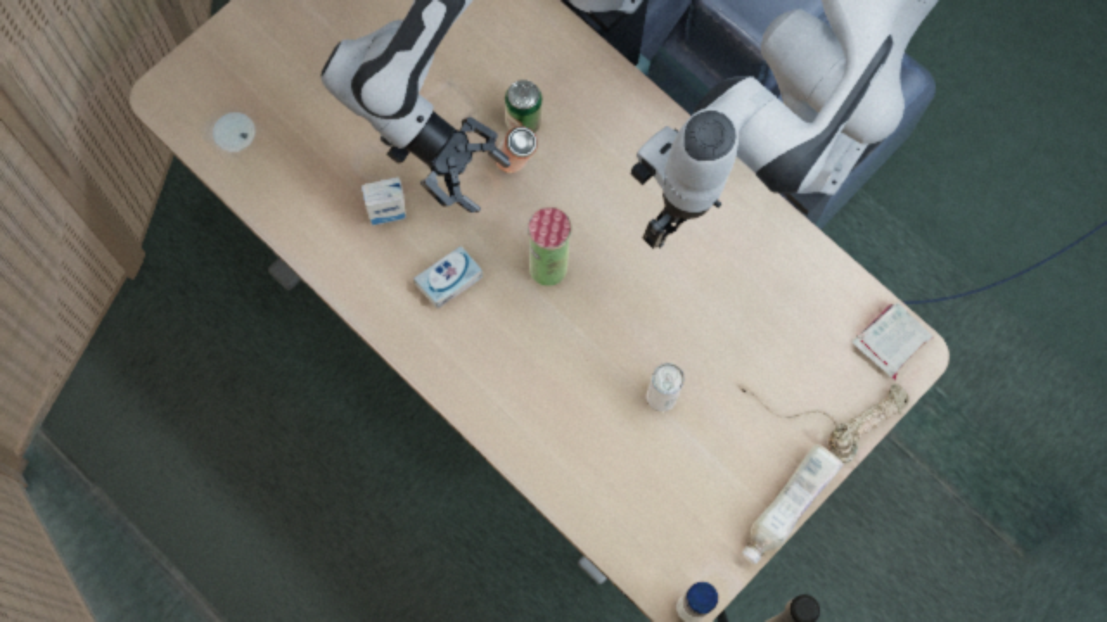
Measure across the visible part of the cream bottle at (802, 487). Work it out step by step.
Actual span: about 20.5 cm
Edges: (755, 550), (830, 452)
Apparent span = sqrt((830 - 755)^2 + (550 - 452)^2) = 123 px
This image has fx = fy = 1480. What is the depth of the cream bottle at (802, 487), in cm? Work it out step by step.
Depth = focal length * actual span / apparent span = 1480 * 20.5 / 123 = 246.7 cm
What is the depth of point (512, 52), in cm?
270.6
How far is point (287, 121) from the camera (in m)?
2.660
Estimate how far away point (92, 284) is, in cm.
316.4
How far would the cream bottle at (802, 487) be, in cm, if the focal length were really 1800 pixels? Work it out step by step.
Depth = focal length * actual span / apparent span = 1800 * 20.5 / 123 = 300.0 cm
